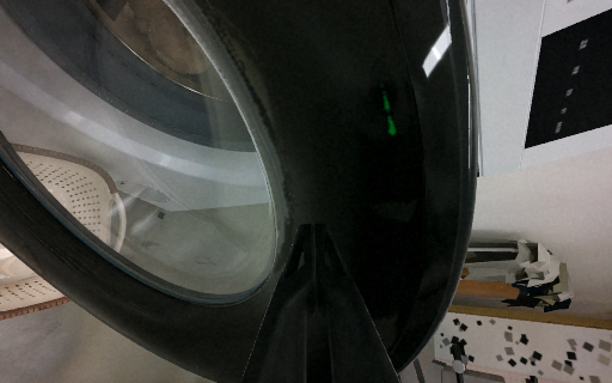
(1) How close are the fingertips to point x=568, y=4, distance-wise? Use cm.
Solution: 23.5
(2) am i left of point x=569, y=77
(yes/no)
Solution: yes
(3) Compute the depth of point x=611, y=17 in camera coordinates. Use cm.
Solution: 19.3
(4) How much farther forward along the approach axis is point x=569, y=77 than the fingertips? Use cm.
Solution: 17.4
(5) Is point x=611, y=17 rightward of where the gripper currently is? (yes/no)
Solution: yes
